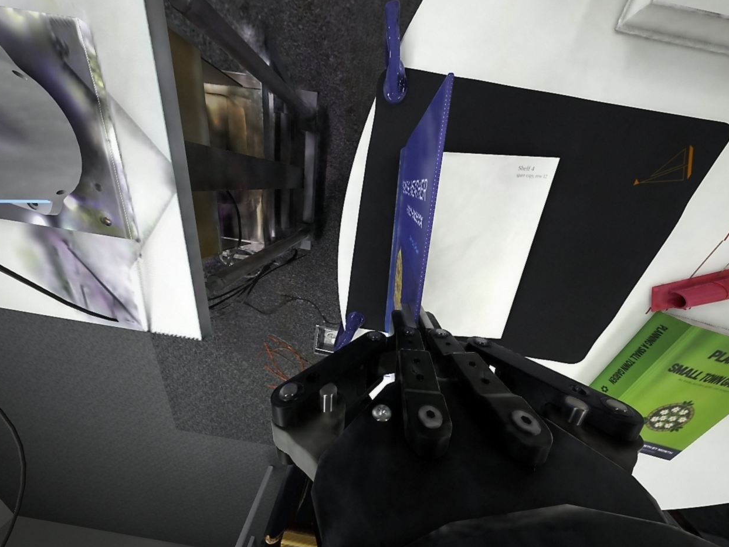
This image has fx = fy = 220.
I'm trying to tell which is farther from the camera, pixel (551, 30) or pixel (615, 377). Reply in plain English. The farther one is pixel (615, 377).
Between pixel (610, 52) and pixel (535, 283), how far is it? Reply in plain English. Looks like 28.0 cm.
Camera distance of the blue clamp @ (394, 71)? Reply in plain English. Maybe 25.2 cm.
Does pixel (535, 283) sit beyond the 20 cm mark from the camera? True or false? true
Work out how far the open book @ (440, 247) is from the camera's viewpoint. Reply in plain English. It's 29.7 cm away.
What's the range from the camera to pixel (678, 70)? Reply in plain English. Maybe 24.9 cm.
